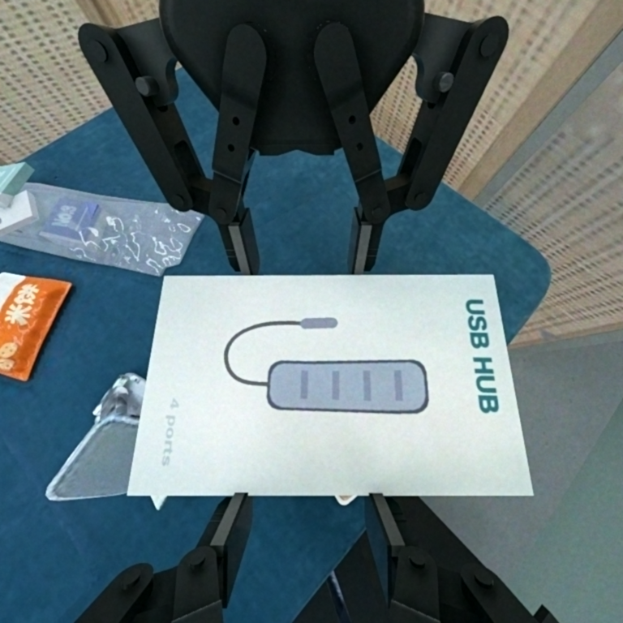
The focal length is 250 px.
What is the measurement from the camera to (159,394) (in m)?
0.129

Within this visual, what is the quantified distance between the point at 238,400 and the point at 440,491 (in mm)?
109

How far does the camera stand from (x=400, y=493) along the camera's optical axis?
118mm

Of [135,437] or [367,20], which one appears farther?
[135,437]

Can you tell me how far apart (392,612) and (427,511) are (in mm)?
466

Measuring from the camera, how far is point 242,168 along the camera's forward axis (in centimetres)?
10.0

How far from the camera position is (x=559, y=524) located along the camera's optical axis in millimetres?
866

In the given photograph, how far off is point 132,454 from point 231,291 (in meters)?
0.175

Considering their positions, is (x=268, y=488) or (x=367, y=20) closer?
(x=367, y=20)

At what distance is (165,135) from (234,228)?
43 millimetres

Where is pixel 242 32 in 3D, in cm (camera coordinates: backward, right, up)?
(-7.2, -2.0, 8.1)

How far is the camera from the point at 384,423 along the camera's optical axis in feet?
0.412

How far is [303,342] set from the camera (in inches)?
5.33

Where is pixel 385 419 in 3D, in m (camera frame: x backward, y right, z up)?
(-0.126, 0.038, -0.055)

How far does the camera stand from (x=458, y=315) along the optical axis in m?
0.139

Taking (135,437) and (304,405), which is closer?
(304,405)

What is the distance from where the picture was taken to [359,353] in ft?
0.440
